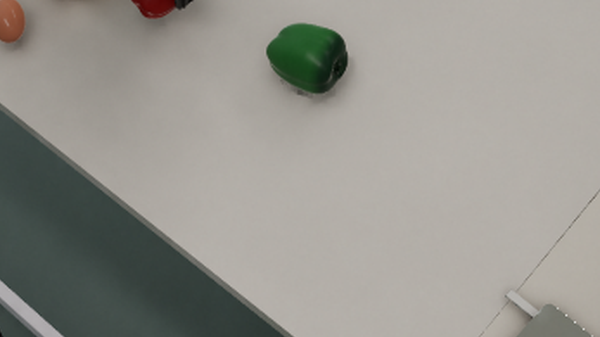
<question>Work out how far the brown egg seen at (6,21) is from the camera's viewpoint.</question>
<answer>1.73 meters.</answer>
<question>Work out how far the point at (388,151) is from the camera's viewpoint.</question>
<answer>1.70 meters.</answer>
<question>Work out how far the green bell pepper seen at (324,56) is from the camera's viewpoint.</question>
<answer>1.67 meters.</answer>
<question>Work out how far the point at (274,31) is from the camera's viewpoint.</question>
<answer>1.77 meters.</answer>
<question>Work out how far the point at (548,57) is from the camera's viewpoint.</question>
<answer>1.76 meters.</answer>
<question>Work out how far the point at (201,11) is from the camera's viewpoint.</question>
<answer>1.78 meters.</answer>
